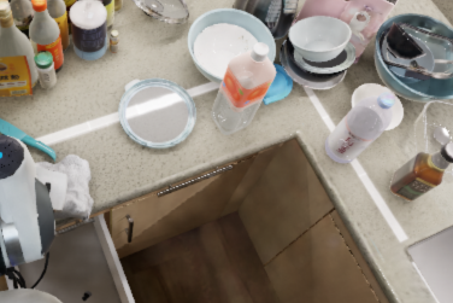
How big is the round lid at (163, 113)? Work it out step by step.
Physical size ≈ 18.9 cm
Edges: (118, 113), (196, 113)
Apparent size = 196 - 118 = 78 px
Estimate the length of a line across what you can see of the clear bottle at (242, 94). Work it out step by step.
Physical size ≈ 10.0 cm
Edges: (221, 83), (260, 103)
Apparent size = √((260 - 221)² + (103 - 83)²) = 44 px
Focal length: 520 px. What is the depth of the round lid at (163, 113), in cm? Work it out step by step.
Depth = focal length · physical size / apparent size = 520 · 18.9 / 78 = 126.0 cm
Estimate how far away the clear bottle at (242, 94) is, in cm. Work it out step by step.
Depth = focal length · physical size / apparent size = 520 · 10.0 / 44 = 118.2 cm
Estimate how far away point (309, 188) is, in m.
1.375
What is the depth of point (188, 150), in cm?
123.5
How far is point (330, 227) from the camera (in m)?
1.325
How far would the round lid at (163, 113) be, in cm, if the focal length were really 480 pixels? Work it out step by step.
Depth = focal length · physical size / apparent size = 480 · 18.9 / 78 = 116.3 cm
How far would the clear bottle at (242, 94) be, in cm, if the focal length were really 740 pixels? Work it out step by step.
Depth = focal length · physical size / apparent size = 740 · 10.0 / 44 = 168.2 cm
